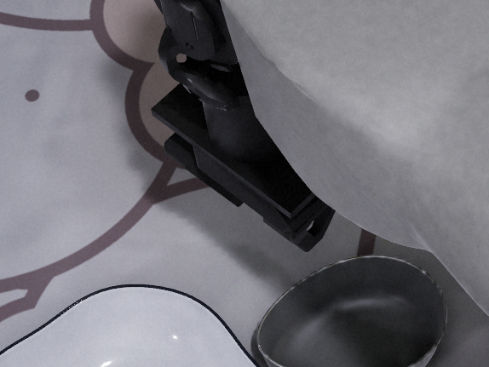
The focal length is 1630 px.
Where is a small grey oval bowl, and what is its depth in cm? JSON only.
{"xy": [386, 342], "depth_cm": 102.1}
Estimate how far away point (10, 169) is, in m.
1.119
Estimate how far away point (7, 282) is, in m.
1.072
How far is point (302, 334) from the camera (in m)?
1.028
